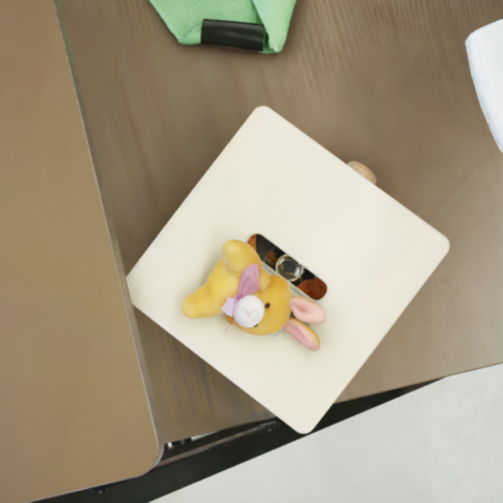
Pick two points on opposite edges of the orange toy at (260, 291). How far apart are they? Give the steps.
Physical size ≈ 7.2 cm
Edges: (207, 277), (323, 308)
Apparent size = √((323 - 207)² + (308 - 277)²) = 120 px
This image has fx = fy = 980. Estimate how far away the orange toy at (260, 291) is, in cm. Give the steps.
Distance = focal length · physical size / apparent size = 980 · 7.2 / 120 = 58.8 cm
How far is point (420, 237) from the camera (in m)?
0.60
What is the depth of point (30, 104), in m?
0.61
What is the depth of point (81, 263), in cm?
59.8
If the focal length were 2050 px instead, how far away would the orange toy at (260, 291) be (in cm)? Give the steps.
Distance = focal length · physical size / apparent size = 2050 · 7.2 / 120 = 123.0 cm
